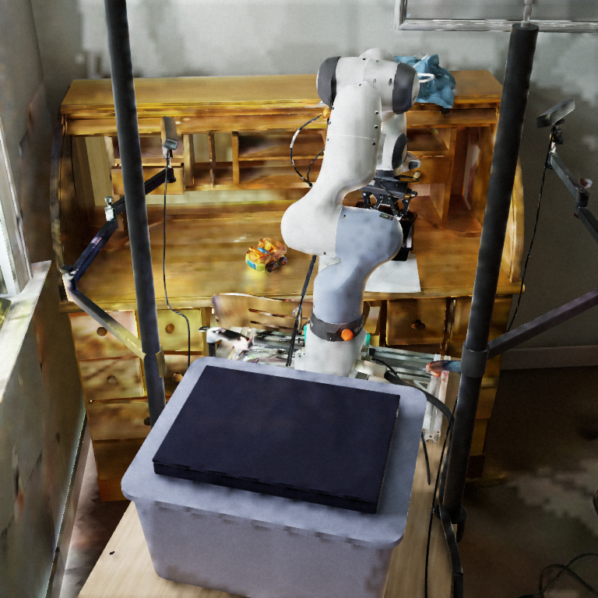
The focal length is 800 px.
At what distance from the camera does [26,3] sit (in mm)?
2216

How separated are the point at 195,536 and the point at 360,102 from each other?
0.881 metres

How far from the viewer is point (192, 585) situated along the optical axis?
136.5cm

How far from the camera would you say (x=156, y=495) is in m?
1.247

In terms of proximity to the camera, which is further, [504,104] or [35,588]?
[35,588]

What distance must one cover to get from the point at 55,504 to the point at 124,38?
1529mm

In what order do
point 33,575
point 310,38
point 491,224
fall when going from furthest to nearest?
point 310,38
point 33,575
point 491,224

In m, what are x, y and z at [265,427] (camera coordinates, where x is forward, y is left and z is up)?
(1.333, 0.056, -0.214)

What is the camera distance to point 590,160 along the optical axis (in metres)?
2.682

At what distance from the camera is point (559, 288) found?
9.704 feet

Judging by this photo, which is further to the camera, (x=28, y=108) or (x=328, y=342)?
(x=28, y=108)

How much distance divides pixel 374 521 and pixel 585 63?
6.061ft

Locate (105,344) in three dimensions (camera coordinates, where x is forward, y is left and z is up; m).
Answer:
(2.207, 0.531, -0.125)

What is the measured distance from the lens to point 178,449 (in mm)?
1287

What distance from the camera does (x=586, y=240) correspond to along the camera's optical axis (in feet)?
9.360

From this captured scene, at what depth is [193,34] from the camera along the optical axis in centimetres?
235.9

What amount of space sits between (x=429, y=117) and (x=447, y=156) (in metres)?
0.151
